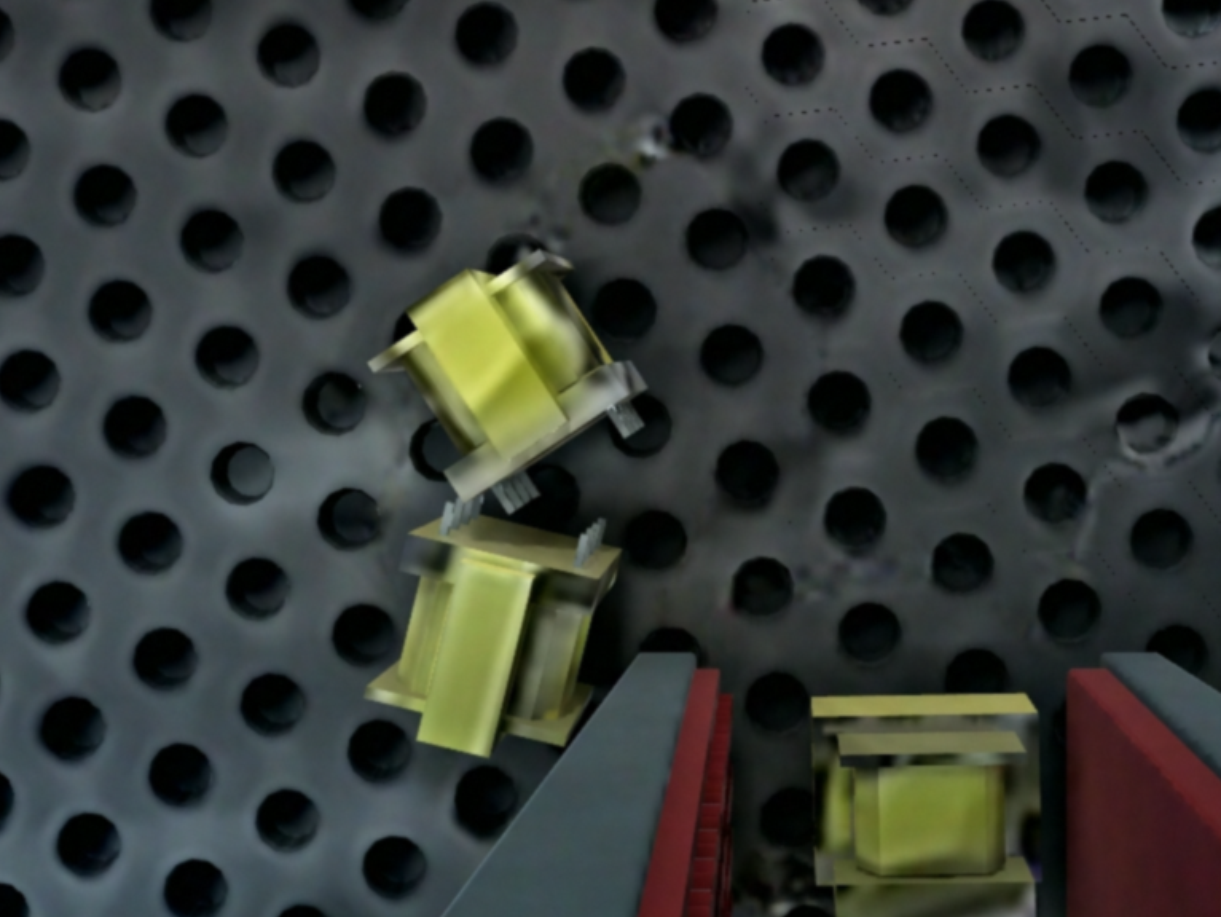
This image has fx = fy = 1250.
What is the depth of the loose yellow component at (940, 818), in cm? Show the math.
Real size ≈ 1.8 cm
Endpoints: (814, 821), (1040, 817)
Size in pixels = √((1040 − 814)² + (821 − 817)²) = 226 px
Depth = focal length × real size / size in pixels = 1250 × 1.8 / 226 = 10.0 cm
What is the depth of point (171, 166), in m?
0.108
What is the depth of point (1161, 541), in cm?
10.9
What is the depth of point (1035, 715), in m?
0.097
